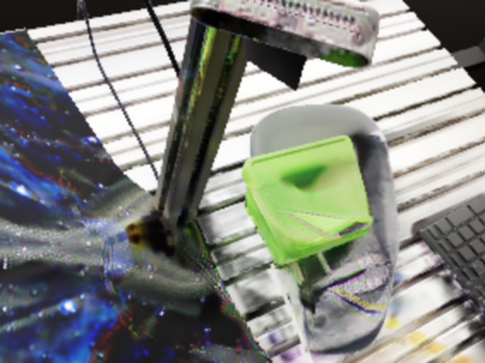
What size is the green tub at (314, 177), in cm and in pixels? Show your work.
Real size ≈ 11.7 cm
Edge pixels: (250, 218), (363, 186)
Size in the image = √((363 - 250)² + (218 - 186)²) = 117 px
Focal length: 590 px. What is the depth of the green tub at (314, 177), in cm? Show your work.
Distance from the camera = focal length × real size / size in the image = 590 × 11.7 / 117 = 59.0 cm
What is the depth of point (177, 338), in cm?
53.3
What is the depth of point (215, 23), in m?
0.280
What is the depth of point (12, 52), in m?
0.672
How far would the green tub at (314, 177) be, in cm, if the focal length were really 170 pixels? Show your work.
Distance from the camera = focal length × real size / size in the image = 170 × 11.7 / 117 = 17.0 cm
